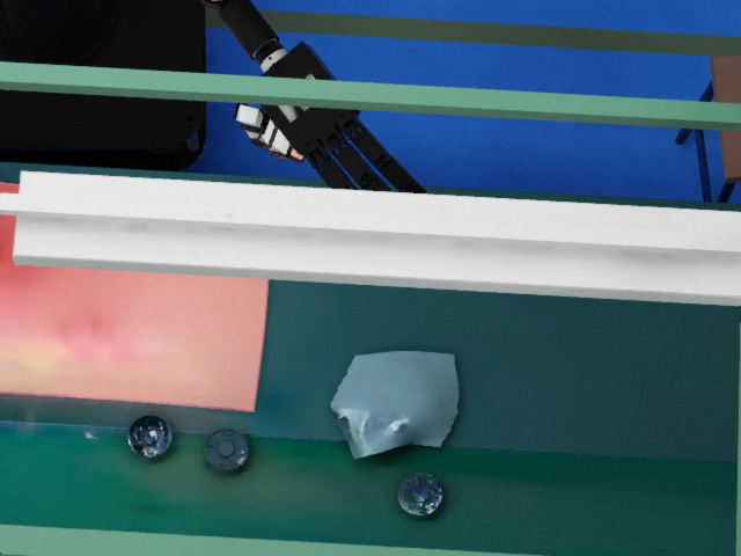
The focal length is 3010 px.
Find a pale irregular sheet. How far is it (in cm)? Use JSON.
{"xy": [371, 389], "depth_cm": 481.7}
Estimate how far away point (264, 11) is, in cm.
589.7
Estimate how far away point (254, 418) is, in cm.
482.3
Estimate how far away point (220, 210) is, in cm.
383.2
